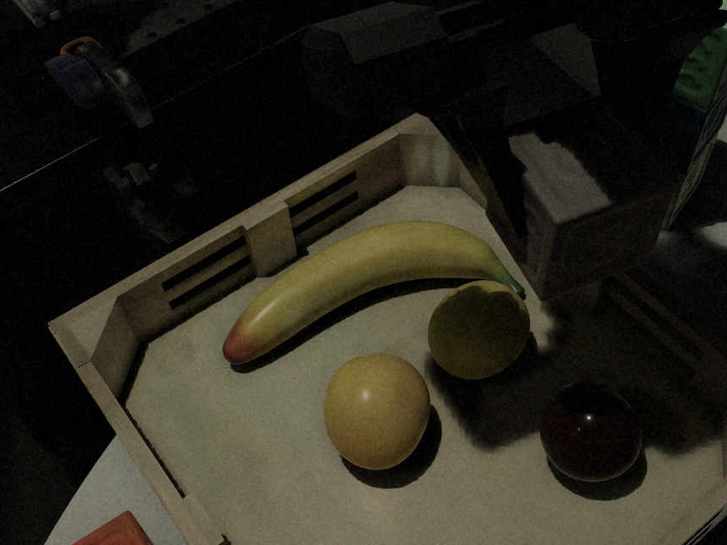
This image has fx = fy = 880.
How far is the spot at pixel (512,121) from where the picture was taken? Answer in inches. 64.4 in
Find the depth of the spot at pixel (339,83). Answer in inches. 11.5 in
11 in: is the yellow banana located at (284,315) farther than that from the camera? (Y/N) Y
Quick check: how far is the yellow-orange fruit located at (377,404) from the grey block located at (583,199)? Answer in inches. 6.4 in
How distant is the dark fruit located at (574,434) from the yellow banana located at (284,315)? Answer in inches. 6.9 in
